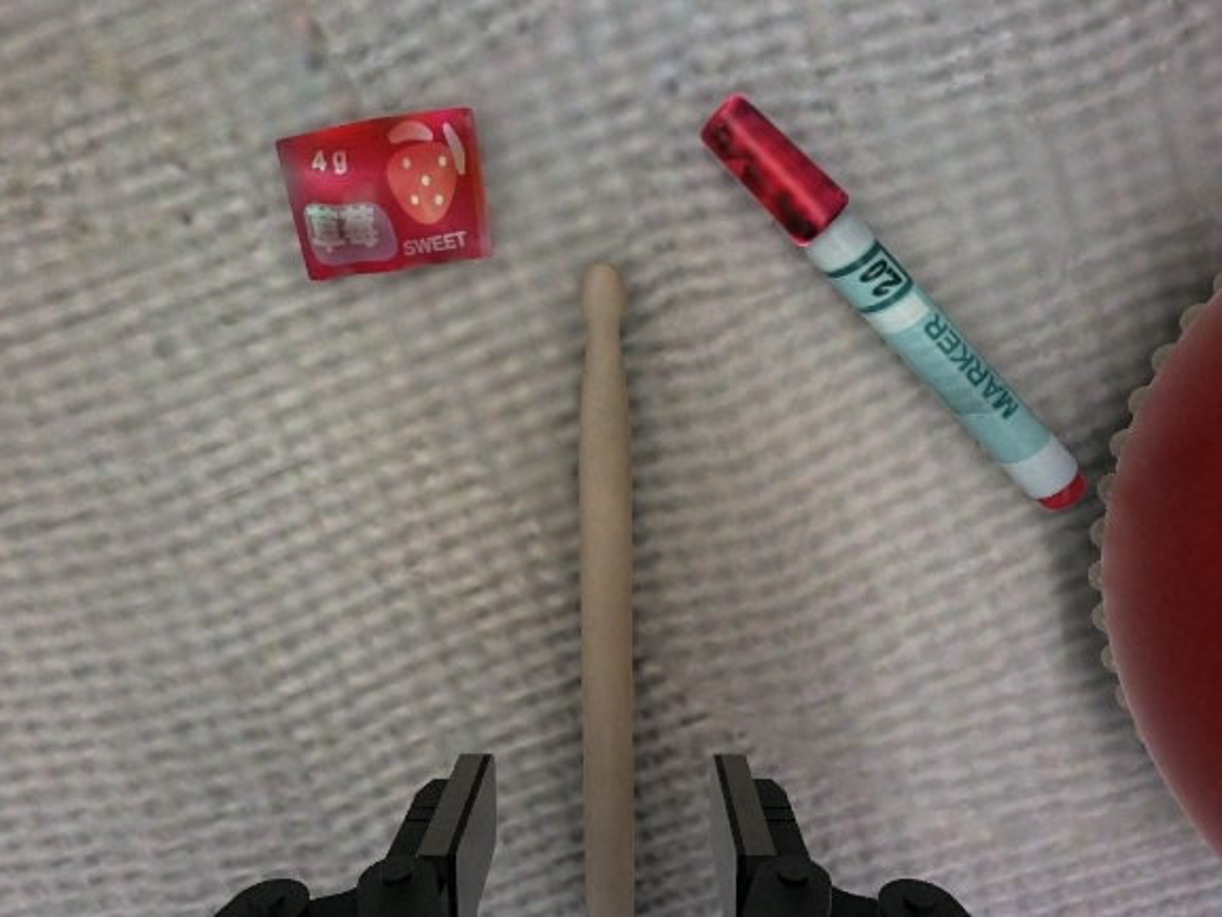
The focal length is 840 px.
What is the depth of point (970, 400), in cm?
23.5
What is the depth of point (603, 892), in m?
0.259
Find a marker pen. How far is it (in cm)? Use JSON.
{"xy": [834, 245], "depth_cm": 22.8}
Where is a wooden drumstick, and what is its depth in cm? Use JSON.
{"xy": [605, 285], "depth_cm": 23.3}
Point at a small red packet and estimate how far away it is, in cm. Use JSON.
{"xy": [387, 209], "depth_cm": 23.3}
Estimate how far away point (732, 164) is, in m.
0.228
